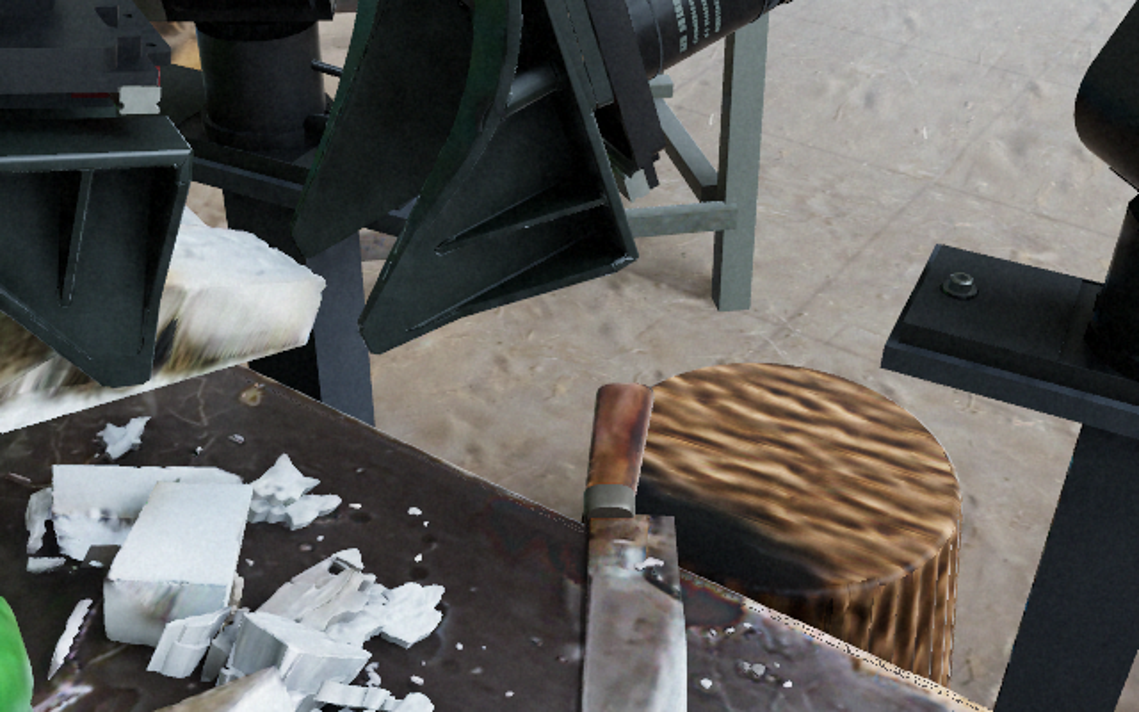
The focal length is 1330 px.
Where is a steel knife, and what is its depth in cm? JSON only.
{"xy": [632, 636], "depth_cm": 43.0}
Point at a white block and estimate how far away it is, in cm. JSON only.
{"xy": [198, 522], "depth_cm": 43.0}
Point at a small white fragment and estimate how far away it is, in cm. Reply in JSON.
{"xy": [312, 509], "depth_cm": 47.3}
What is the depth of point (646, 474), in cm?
89.0
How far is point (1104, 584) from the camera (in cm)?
61.3
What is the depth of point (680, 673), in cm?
41.8
